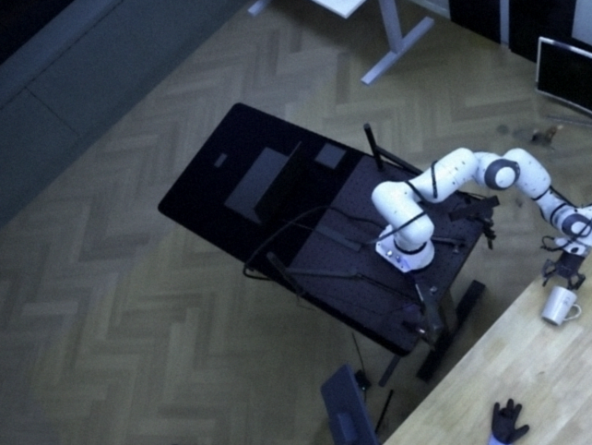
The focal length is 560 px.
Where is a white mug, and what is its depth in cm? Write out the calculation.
Pixel: (556, 310)
Edges: (555, 325), (570, 291)
Apparent size = √((570 − 555)² + (325 − 291)²) = 37 px
Real size ≈ 13.8 cm
Depth = focal length × real size / apparent size = 560 × 13.8 / 37 = 208.9 cm
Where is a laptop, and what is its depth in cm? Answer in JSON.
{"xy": [267, 170], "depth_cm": 258.5}
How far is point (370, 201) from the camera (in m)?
2.340
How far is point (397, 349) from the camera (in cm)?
203.7
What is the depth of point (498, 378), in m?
2.065
